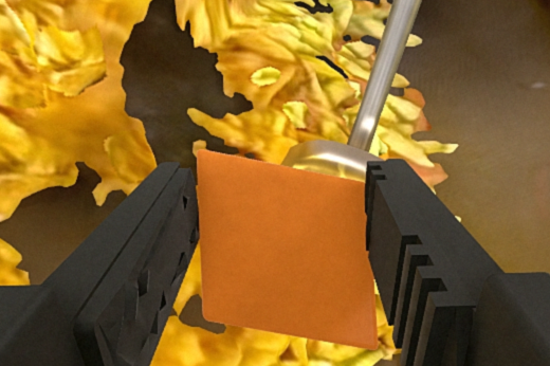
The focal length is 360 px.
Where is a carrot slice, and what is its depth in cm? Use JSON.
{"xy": [310, 251], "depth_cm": 6.8}
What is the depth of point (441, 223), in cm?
4.8
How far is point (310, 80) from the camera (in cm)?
28.5
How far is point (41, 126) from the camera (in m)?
0.254
